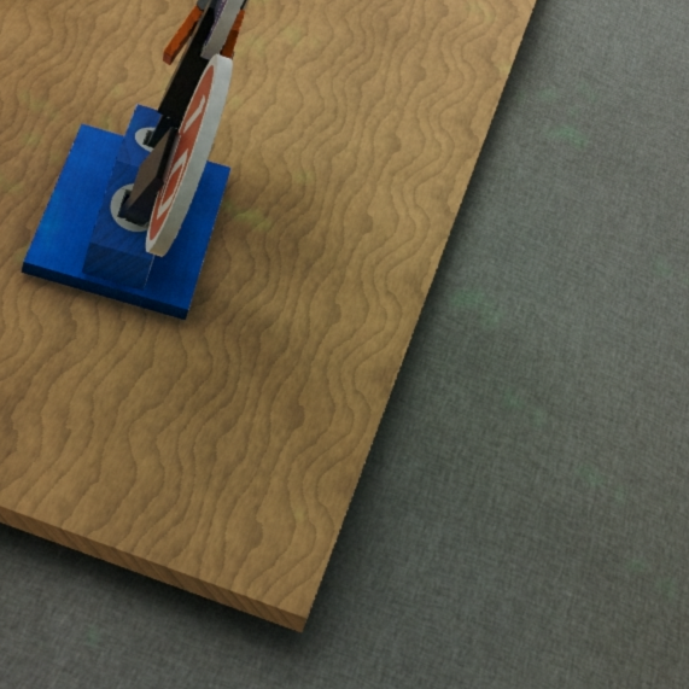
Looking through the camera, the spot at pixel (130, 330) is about 30.0 inches away.
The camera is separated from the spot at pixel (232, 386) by 29.6 inches.
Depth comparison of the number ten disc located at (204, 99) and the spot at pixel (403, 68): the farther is the spot at pixel (403, 68).
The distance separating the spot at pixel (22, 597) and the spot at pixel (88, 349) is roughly 4.1 inches.
